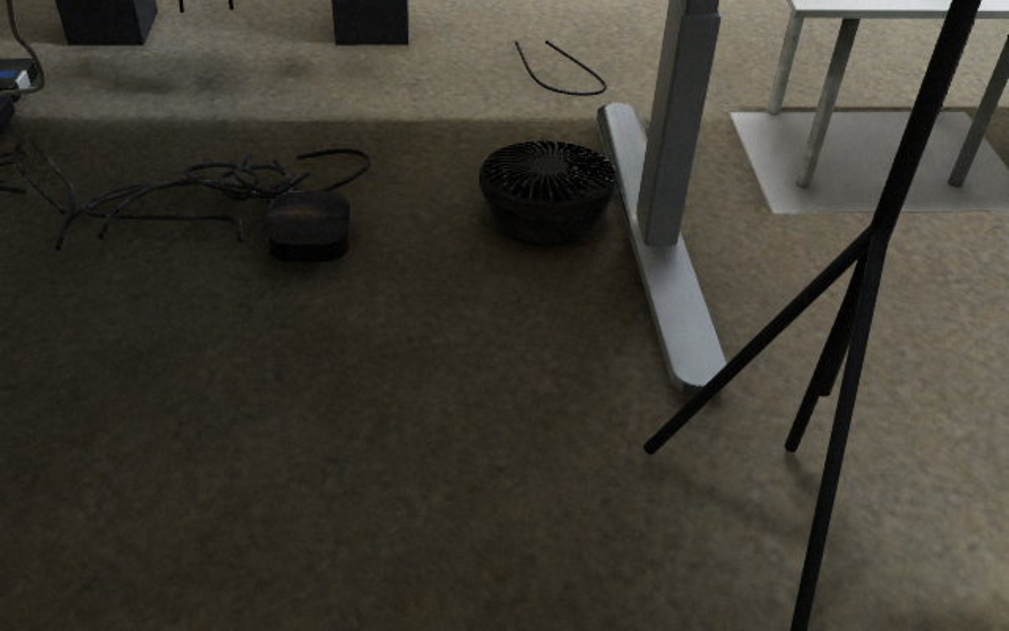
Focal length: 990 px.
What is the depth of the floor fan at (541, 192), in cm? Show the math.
Actual size: about 19.5 cm
Edge pixels: (479, 187), (611, 199)
Size in pixels = sqrt((611 - 479)^2 + (199 - 187)^2) = 133 px
Distance from the camera = focal length * actual size / size in pixels = 990 * 19.5 / 133 = 145.2 cm
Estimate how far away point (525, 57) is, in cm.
189.3
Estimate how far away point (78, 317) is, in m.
1.334
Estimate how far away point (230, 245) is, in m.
1.456
